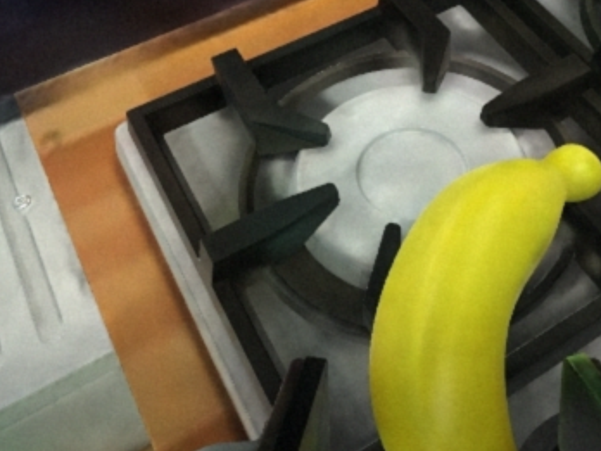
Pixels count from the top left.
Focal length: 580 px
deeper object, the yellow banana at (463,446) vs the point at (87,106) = the point at (87,106)
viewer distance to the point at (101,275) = 19.8 centimeters
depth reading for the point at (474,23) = 21.2 centimeters
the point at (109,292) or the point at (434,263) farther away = the point at (109,292)
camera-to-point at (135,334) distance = 18.6 centimeters
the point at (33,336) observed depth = 19.2 centimeters
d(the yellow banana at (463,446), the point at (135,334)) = 11.7 centimeters
